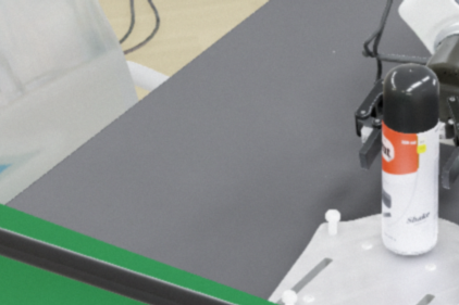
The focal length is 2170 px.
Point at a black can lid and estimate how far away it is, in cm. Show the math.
Pixel: (412, 99)
Edges: (411, 62), (411, 133)
Size in the image = 133 − 62 = 71 px
Real size ≈ 6.4 cm
Distance = focal length × real size ÷ size in the image = 2170 × 6.4 ÷ 71 = 195.6 cm
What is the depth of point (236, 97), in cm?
234.2
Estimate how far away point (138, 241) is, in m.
2.12
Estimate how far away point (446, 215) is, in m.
2.15
